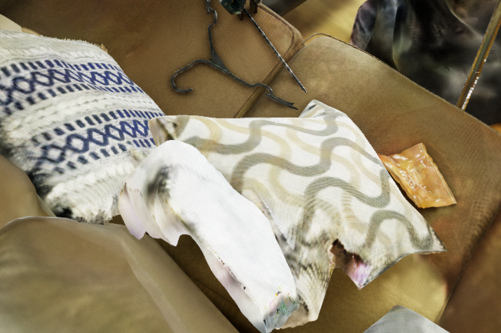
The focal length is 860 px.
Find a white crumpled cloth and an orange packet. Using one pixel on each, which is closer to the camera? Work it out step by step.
White crumpled cloth: at (172, 189), depth ~ 127.4 cm
Orange packet: at (427, 184), depth ~ 168.6 cm
Comparison: 127.4 < 168.6
Answer: white crumpled cloth
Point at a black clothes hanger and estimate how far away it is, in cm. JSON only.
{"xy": [216, 62], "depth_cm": 180.4}
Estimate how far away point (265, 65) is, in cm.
182.7
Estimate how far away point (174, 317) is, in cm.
118.8
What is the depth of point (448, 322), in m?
1.59
